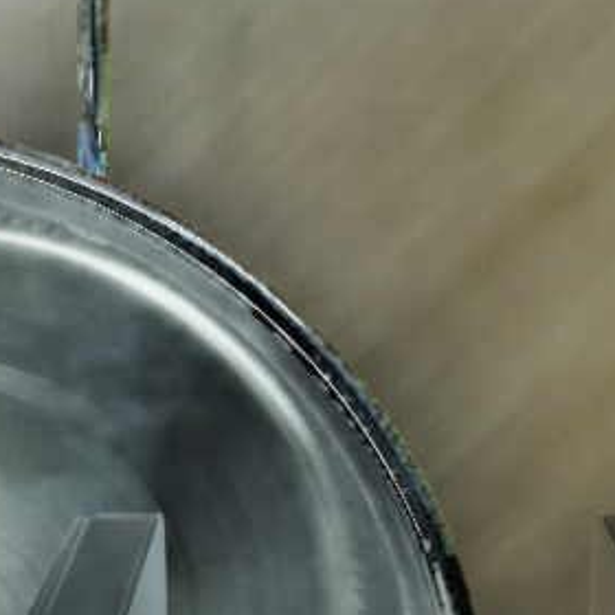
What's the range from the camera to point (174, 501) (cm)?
14.9 cm
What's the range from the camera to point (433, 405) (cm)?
14.8 cm
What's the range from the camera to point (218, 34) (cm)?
14.3 cm
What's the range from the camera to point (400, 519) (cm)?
12.3 cm
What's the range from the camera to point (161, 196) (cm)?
14.5 cm
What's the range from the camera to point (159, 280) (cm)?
14.5 cm
